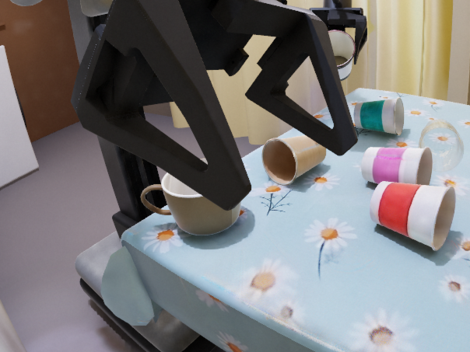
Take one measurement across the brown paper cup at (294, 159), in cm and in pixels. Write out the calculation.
Actual size ≈ 6.5 cm
Edges: (280, 139), (304, 172)
Size in the image = √((304 - 280)² + (172 - 139)²) = 41 px
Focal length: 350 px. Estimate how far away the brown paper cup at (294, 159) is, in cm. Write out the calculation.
Depth = focal length · actual size / size in the image = 350 · 6.5 / 41 = 55.5 cm
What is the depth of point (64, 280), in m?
1.074
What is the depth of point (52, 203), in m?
1.573
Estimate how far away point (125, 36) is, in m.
0.103
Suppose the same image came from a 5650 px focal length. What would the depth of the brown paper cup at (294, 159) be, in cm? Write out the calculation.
Depth = focal length · actual size / size in the image = 5650 · 6.5 / 41 = 895.7 cm
